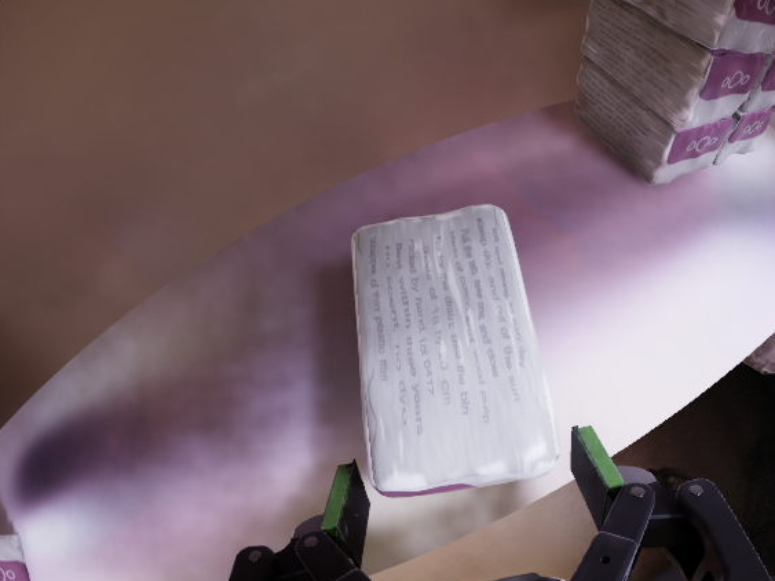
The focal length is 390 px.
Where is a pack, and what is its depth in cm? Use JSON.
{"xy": [465, 393], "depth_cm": 11.6}
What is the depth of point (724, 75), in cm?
13.1
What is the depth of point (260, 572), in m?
0.09
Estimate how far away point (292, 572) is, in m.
0.10
